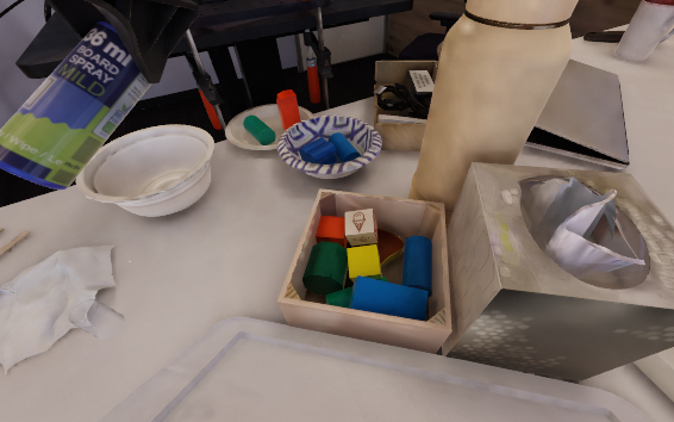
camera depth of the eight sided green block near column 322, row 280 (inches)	9.9
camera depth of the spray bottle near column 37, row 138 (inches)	8.7
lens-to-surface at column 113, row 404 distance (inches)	8.9
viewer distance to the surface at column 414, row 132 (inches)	16.4
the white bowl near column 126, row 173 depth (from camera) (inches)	15.6
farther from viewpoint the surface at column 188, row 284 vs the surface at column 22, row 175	surface at column 188, row 284
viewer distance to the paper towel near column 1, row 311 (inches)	11.2
